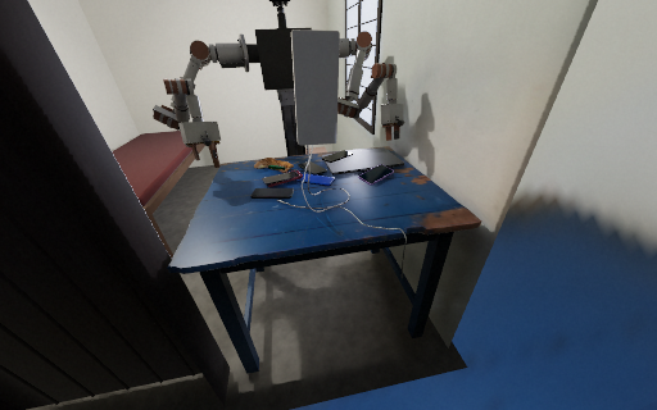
[request] Please verify whether the lens is less than 93 centimetres from the yellow brown cloth located at (273, 162). Answer yes or no.
[reply] No.
[request] If I'm looking through this camera, how far away is the wall socket located at (324, 50) in cm? Round it. Say it as you would aloud.
[reply] Forty-five centimetres.
[request] Of the point at (386, 122) and the point at (352, 229), which one is farther from the camera?
[reply] The point at (386, 122).
[request] what is distance between the wall socket located at (324, 50) and the phone located at (374, 174)
Report lengths in cm. Round it. Say it as you would aloud.
[reply] Sixty-nine centimetres.
[request] For the phone located at (374, 174) and the point at (329, 206), whose distance to the camera is larger?
[reply] The phone located at (374, 174).
[request] Which one is closer to the lens, the point at (393, 290) or the point at (243, 268), in this image?
[reply] The point at (243, 268).
[request] what's the real distance the yellow brown cloth located at (273, 162) to the point at (393, 290)
Report lengths in cm. Round it. Say it as you would aloud.
[reply] One hundred four centimetres.
[request] How much distance lies between the point at (243, 268) and the point at (392, 308), point to point in cm? Round it. Say it as you would aloud.
[reply] Ninety-five centimetres.
